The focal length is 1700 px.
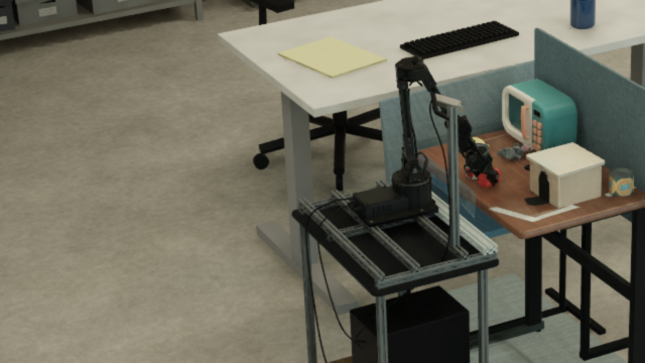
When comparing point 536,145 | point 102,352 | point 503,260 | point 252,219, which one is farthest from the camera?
point 252,219

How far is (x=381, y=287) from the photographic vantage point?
406.3 cm

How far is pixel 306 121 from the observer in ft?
17.314

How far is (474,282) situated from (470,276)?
0.043 m

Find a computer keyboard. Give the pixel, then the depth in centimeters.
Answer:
(435,41), 526.7 centimeters

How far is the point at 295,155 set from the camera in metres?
5.305

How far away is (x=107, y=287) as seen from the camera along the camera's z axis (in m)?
5.481

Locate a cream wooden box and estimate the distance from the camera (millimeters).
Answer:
(553, 183), 4325 millimeters

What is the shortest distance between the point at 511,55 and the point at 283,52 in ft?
2.310

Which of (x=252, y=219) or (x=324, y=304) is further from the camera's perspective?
(x=252, y=219)

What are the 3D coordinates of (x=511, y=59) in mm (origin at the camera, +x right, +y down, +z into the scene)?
(572, -368, 5146)

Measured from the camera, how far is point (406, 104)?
427.0cm

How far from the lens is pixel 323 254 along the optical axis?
5.616 meters

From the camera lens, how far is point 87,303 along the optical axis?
539.5 centimetres

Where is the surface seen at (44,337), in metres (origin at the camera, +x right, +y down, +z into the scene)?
(-0.851, 0.477, 5.208)

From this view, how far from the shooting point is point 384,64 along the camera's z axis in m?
5.169

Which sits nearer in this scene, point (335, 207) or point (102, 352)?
point (335, 207)

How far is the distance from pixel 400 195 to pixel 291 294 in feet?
3.695

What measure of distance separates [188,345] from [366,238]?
1019mm
